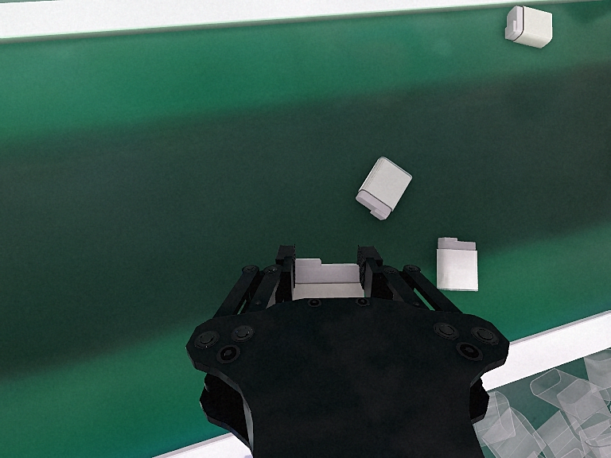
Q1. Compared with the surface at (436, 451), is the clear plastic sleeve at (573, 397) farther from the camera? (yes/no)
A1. Yes

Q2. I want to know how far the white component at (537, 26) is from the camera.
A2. Approx. 31.4 cm

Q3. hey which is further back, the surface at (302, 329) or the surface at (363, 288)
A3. The surface at (363, 288)

